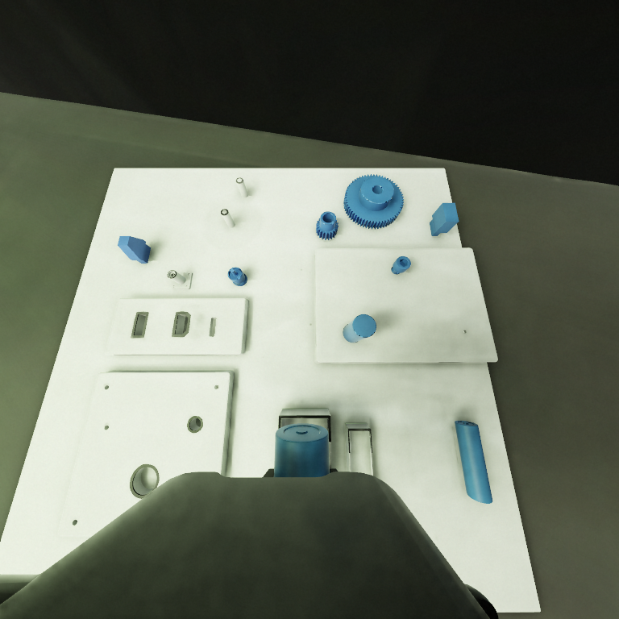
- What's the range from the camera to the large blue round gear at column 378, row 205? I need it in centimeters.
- 19.8 cm
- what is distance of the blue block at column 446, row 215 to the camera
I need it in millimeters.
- 186 mm
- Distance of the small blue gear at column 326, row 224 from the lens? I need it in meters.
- 0.189 m
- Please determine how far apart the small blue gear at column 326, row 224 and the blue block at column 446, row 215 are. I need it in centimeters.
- 11.2 cm
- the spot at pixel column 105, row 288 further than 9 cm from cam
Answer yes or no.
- yes
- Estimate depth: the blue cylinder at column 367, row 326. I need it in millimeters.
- 135 mm
